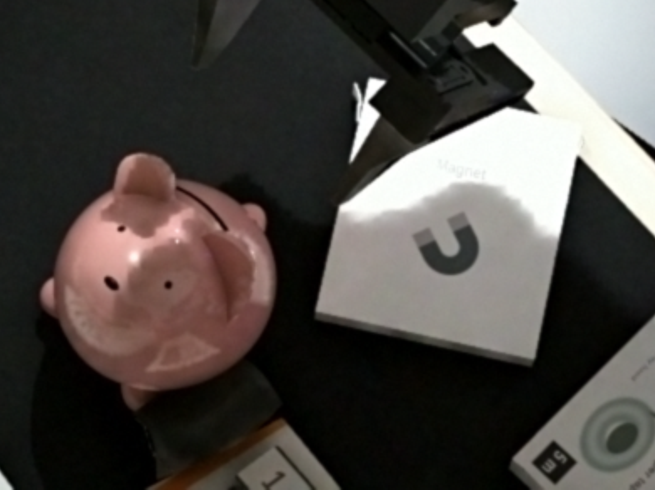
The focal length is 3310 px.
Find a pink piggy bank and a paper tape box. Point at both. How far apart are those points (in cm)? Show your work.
Pink piggy bank: at (113, 292), depth ≈ 112.6 cm
Paper tape box: at (625, 425), depth ≈ 120.8 cm
Difference in the image plane ≈ 18.8 cm
Depth difference = 120.8 − 112.6 = 8.2 cm
Total distance = √(difference in the image plane² + depth difference²) = √(18.8² + 8.2²) = 20.5 cm
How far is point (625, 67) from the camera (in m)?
1.31
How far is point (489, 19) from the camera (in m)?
1.08
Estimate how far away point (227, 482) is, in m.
1.20
